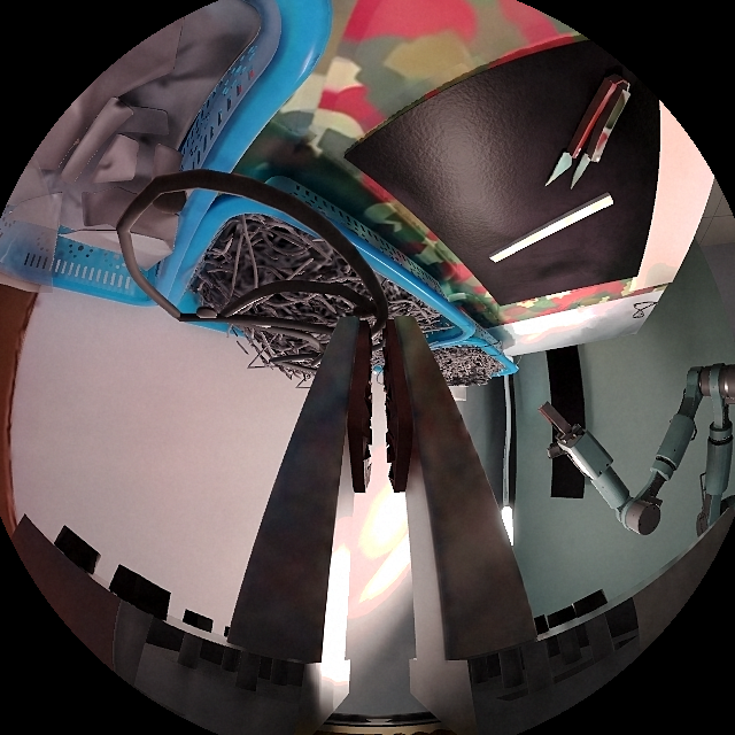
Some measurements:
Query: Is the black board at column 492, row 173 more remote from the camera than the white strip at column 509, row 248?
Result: nope
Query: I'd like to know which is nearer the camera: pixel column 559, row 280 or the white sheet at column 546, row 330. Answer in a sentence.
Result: Pixel column 559, row 280 and the white sheet at column 546, row 330 differ in depth, and the closer of them is pixel column 559, row 280.
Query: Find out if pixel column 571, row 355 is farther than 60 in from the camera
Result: nope
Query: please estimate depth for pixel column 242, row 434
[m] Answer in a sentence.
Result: Seen from the camera, pixel column 242, row 434 lies at a depth of 0.295 m.
